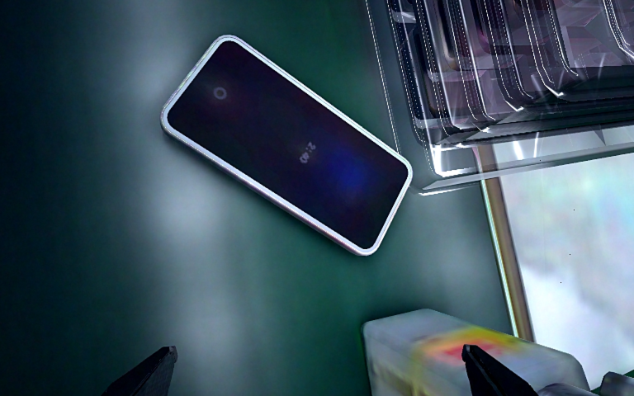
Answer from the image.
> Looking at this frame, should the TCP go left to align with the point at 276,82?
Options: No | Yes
Yes
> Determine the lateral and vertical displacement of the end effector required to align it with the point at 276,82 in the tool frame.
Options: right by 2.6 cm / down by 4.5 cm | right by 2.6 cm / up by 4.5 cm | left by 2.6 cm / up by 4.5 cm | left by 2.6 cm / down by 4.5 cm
left by 2.6 cm / up by 4.5 cm
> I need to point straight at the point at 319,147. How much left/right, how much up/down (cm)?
Right by 0.1 cm / up by 0.8 cm
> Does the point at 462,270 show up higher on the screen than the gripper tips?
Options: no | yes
yes
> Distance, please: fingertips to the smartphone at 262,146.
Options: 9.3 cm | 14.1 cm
14.1 cm
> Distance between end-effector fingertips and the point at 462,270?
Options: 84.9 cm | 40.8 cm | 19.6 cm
19.6 cm
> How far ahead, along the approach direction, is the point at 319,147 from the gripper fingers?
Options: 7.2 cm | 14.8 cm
14.8 cm
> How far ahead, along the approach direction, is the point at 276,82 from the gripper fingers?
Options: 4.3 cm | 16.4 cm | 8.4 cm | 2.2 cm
16.4 cm
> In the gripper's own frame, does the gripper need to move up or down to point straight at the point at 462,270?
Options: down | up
down
